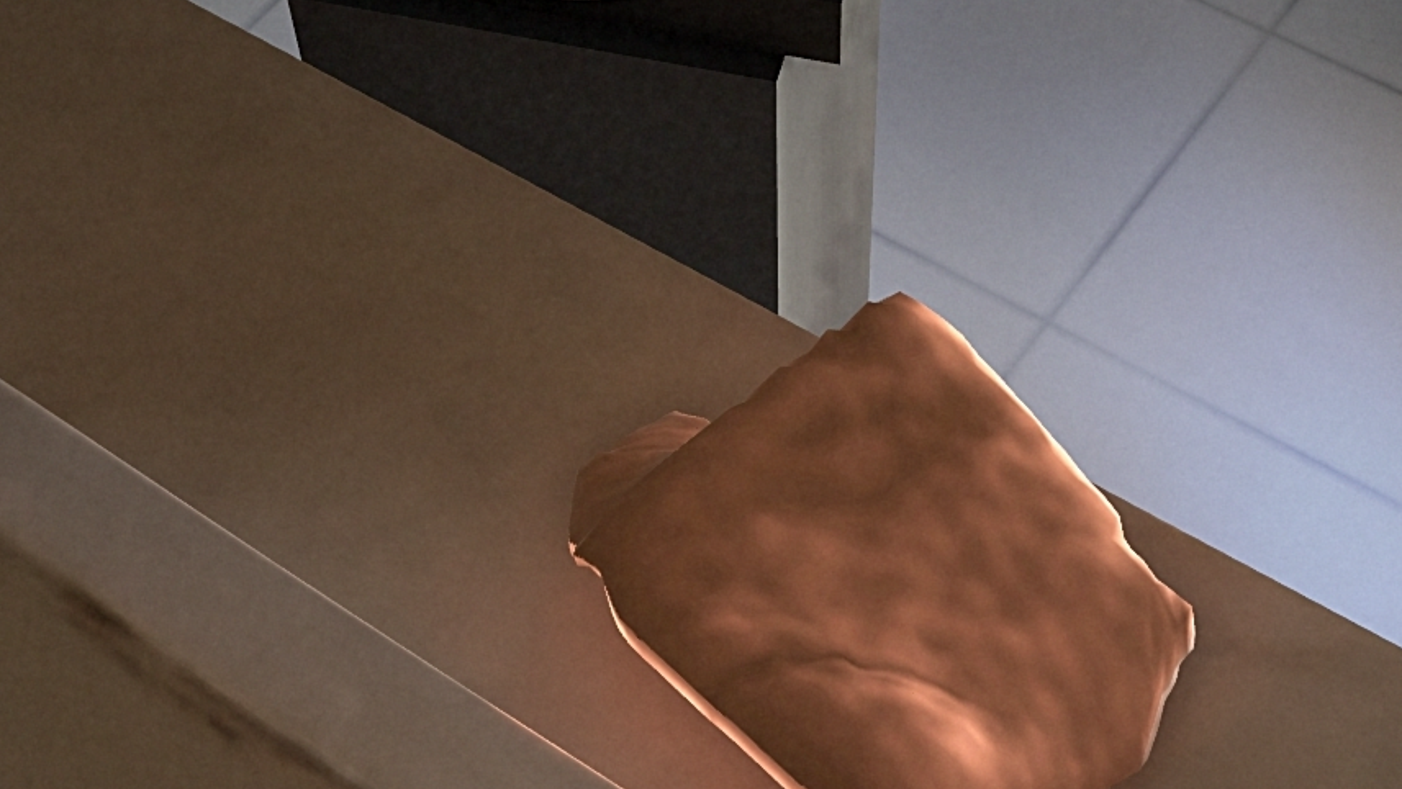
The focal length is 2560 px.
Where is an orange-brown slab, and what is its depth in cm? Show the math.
Pixel: (872, 658)
Edges: (725, 733), (1061, 446)
Size in the image = sqrt((1061 - 725)**2 + (733 - 446)**2) = 442 px
True size ~ 9.8 cm
Distance = focal length * true size / size in the image = 2560 * 9.8 / 442 = 56.8 cm
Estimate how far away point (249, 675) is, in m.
0.54
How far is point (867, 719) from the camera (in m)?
0.52
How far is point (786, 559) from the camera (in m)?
0.54
